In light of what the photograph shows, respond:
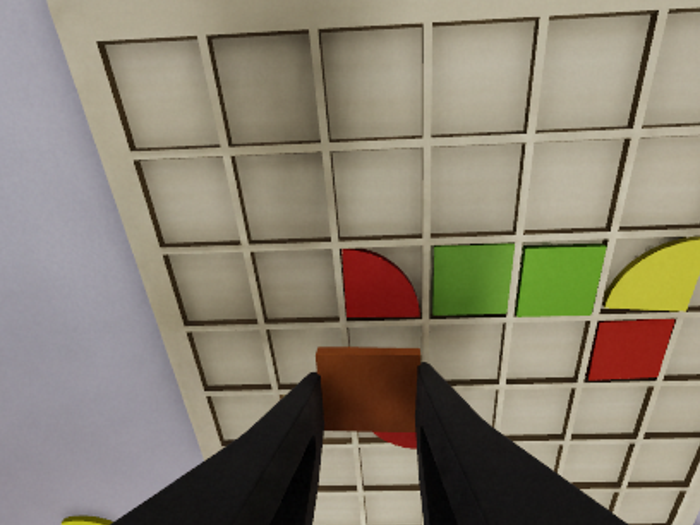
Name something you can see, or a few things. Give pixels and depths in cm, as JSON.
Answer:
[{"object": "red square tile", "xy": [611, 359], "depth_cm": 12.9}, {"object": "orange square tile", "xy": [349, 397], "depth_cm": 9.5}, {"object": "red quarter round tile", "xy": [366, 275], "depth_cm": 12.5}, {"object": "yellow quarter round tile", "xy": [656, 289], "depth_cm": 11.6}, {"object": "green square tile", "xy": [575, 271], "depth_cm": 11.8}]

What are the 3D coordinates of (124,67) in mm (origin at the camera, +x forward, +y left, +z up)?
(112, 59, 51)

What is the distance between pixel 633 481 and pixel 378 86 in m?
0.188

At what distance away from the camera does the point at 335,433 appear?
0.158 meters

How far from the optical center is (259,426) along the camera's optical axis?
0.067 m

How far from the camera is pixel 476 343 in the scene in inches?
5.32

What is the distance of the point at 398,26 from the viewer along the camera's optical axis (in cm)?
10.0

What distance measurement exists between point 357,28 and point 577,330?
11.6cm

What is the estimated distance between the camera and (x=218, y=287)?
135 millimetres

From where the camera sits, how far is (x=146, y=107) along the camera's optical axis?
4.52 inches

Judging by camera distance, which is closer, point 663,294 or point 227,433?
point 663,294

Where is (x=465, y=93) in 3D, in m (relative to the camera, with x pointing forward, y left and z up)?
(0.105, -0.031, 0.045)

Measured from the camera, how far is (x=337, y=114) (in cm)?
11.0

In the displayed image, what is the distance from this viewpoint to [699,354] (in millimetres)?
129

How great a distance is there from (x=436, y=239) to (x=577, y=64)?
0.058 metres

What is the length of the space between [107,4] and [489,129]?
10.1 centimetres

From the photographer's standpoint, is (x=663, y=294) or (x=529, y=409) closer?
(x=663, y=294)

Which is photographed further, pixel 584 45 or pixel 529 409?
pixel 529 409
